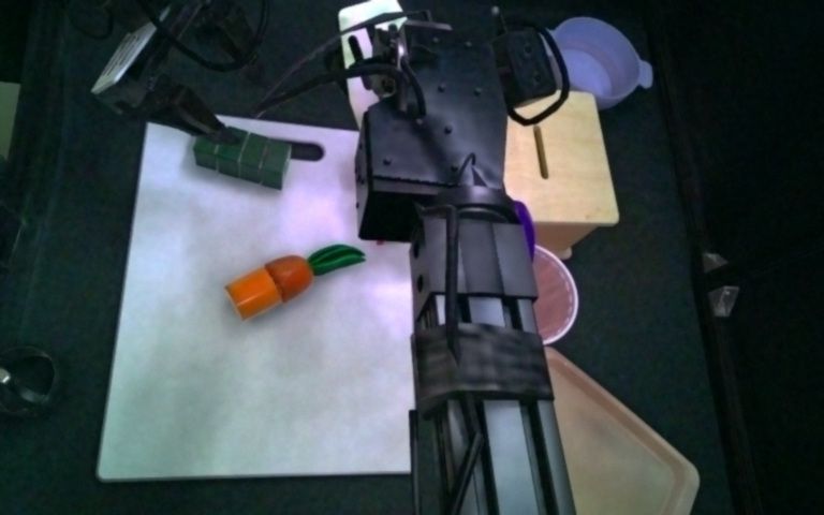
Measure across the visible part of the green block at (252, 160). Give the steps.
Physical size ≈ 4.9 cm
Opposite edges: (248, 181), (258, 134)
Size in pixels = √((258 - 248)² + (181 - 134)²) = 48 px
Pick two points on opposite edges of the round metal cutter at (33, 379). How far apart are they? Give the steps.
Physical size ≈ 5.7 cm
Opposite edges: (33, 347), (33, 416)
Size in pixels = 416 - 347 = 69 px
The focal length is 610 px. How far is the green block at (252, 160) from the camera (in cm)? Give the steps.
Depth = focal length · physical size / size in pixels = 610 · 4.9 / 48 = 62.3 cm
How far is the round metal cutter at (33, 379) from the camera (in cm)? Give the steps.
Depth = focal length · physical size / size in pixels = 610 · 5.7 / 69 = 50.4 cm
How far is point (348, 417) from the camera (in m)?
0.58
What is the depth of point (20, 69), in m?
1.33
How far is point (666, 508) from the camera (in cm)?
62.8
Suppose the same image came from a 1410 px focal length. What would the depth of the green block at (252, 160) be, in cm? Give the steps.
Depth = focal length · physical size / size in pixels = 1410 · 4.9 / 48 = 143.9 cm
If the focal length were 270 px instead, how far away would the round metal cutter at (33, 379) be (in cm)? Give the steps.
Depth = focal length · physical size / size in pixels = 270 · 5.7 / 69 = 22.3 cm
